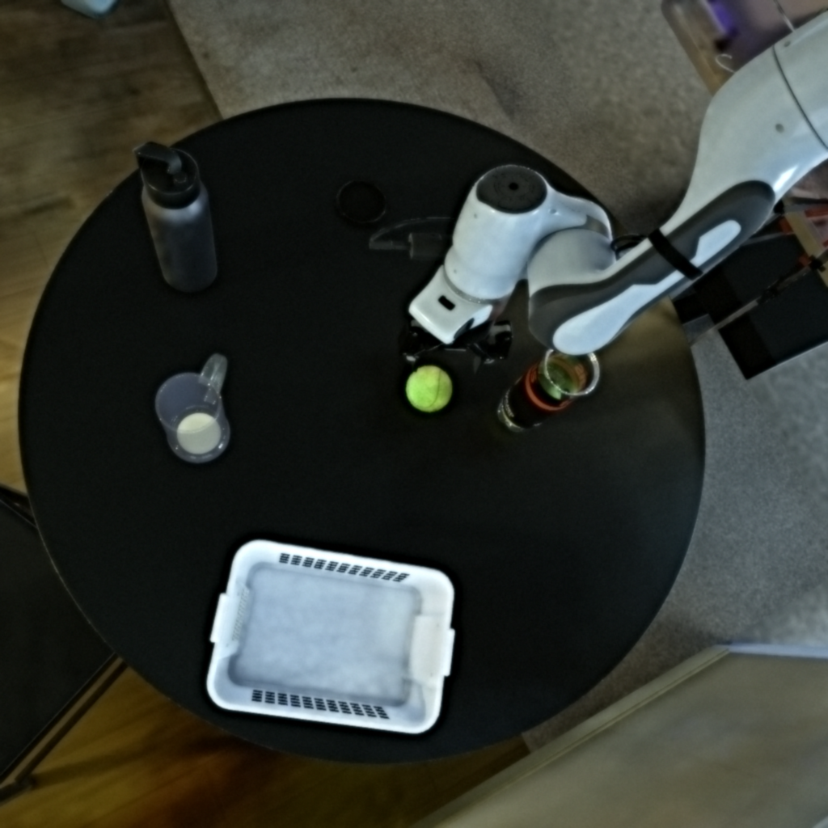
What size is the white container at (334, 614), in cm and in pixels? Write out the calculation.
Actual size: about 29.1 cm
Edges: (214, 620), (451, 651)
Apparent size = sqrt((451 - 214)^2 + (651 - 620)^2) = 239 px
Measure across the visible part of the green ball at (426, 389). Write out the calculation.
Actual size: about 6.8 cm
Edges: (410, 401), (447, 376)
Apparent size = sqrt((447 - 410)^2 + (401 - 376)^2) = 45 px
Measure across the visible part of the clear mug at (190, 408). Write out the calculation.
Actual size: about 7.8 cm
Edges: (156, 410), (222, 407)
Apparent size = sqrt((222 - 156)^2 + (410 - 407)^2) = 66 px
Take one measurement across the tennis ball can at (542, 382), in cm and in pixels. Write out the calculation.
Actual size: about 7.1 cm
Edges: (532, 366), (561, 409)
Apparent size = sqrt((561 - 532)^2 + (409 - 366)^2) = 52 px
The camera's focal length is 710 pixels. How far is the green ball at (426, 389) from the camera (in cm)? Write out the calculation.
Distance = focal length * actual size / apparent size = 710 * 6.8 / 45 = 107.3 cm
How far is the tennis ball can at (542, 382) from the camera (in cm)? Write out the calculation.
Distance = focal length * actual size / apparent size = 710 * 7.1 / 52 = 96.9 cm
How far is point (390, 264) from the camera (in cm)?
114.7
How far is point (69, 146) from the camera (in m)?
1.90
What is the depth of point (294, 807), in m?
1.57
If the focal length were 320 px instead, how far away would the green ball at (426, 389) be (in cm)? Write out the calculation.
Distance = focal length * actual size / apparent size = 320 * 6.8 / 45 = 48.4 cm
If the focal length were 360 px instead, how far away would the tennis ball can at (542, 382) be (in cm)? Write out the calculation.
Distance = focal length * actual size / apparent size = 360 * 7.1 / 52 = 49.2 cm
